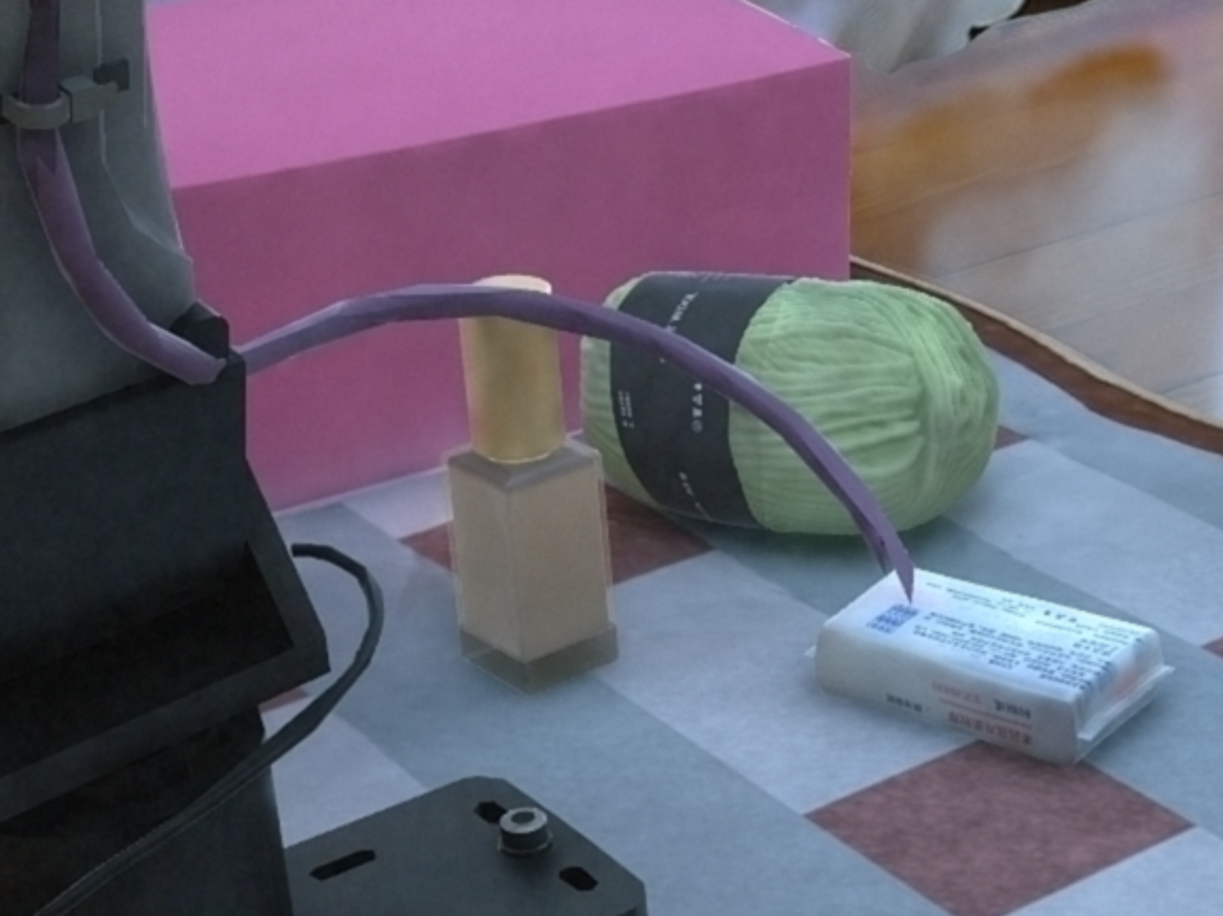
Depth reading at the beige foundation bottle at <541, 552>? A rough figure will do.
About 0.75 meters.
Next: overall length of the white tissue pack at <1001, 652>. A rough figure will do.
close to 0.08 meters
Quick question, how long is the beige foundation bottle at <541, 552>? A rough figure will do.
Best guess, 0.06 meters.
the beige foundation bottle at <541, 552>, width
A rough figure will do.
My estimate is 0.04 meters.
